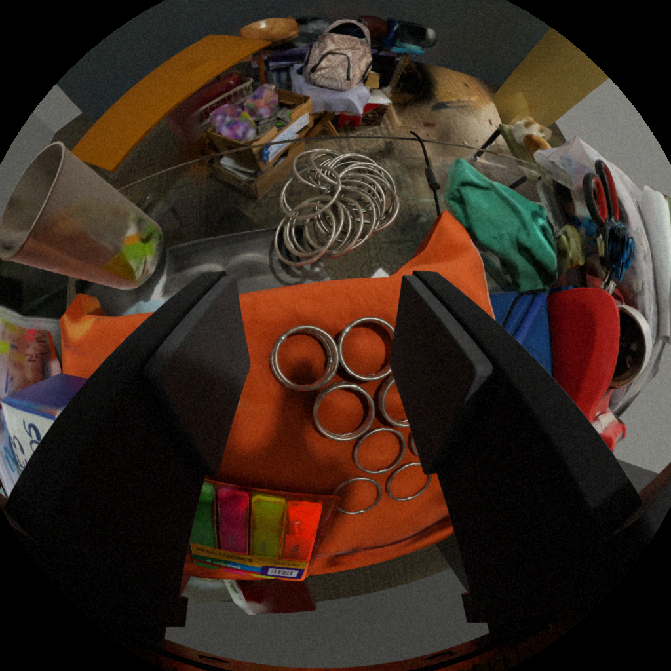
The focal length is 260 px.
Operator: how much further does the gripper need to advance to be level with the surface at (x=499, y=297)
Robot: 137 mm
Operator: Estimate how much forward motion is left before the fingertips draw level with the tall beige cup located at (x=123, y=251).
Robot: 95 mm
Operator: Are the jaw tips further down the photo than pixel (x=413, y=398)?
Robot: no
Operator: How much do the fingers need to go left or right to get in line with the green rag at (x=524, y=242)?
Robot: right: 190 mm
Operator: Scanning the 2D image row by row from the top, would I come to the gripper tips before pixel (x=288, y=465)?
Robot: yes
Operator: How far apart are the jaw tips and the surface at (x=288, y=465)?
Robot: 122 mm
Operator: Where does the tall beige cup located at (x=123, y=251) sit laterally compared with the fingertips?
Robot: left: 143 mm
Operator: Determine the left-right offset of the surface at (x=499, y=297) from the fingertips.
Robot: right: 169 mm
